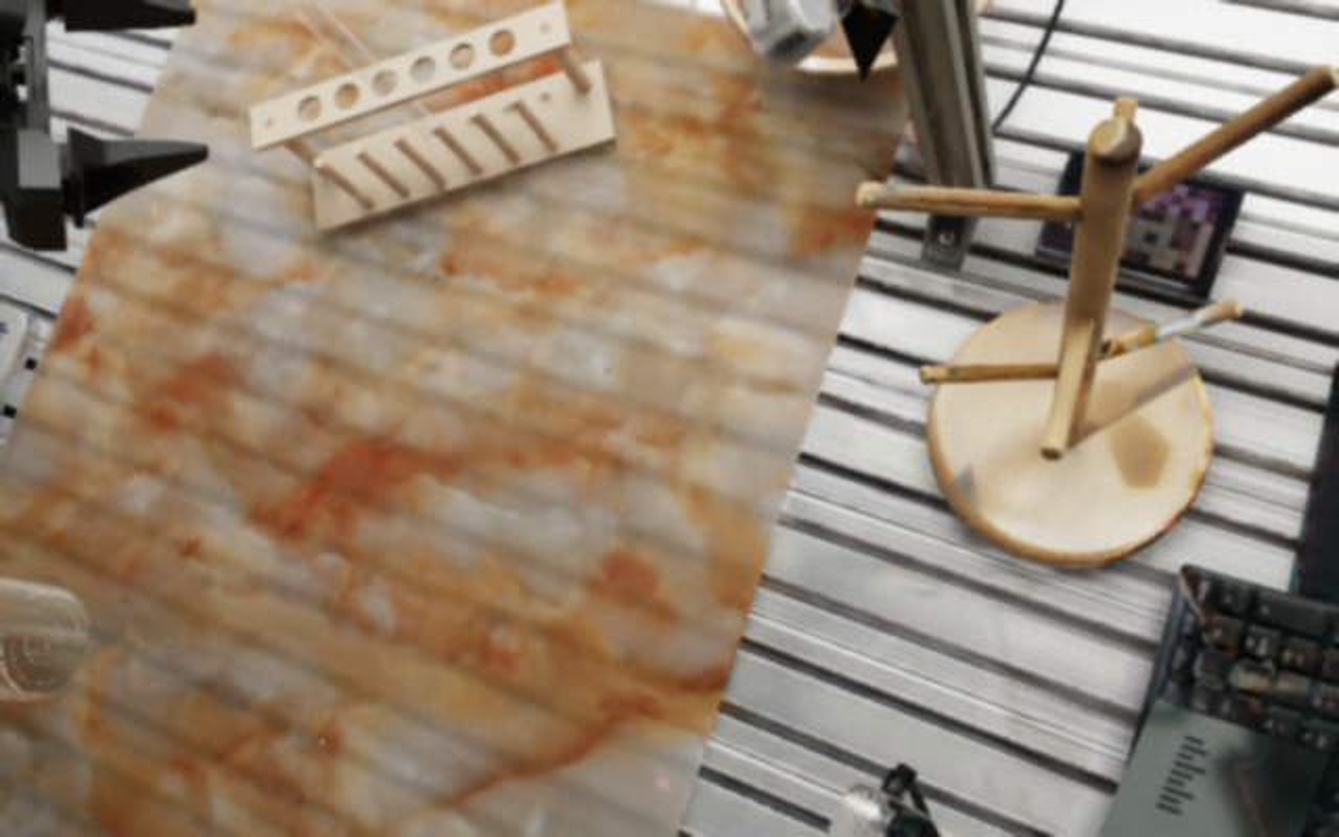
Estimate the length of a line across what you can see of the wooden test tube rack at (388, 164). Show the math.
Physical span ≈ 21.6 cm
Edge pixels: (307, 165), (602, 67)
Span in the image = √((602 - 307)² + (165 - 67)²) = 311 px
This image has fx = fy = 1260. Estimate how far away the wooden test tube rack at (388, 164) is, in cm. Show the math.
Depth = focal length · physical span / span in the image = 1260 · 21.6 / 311 = 87.5 cm
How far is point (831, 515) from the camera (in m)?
0.773
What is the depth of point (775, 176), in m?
0.842
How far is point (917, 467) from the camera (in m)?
0.766
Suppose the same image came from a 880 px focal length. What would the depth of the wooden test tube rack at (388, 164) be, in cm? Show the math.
Depth = focal length · physical span / span in the image = 880 · 21.6 / 311 = 61.1 cm
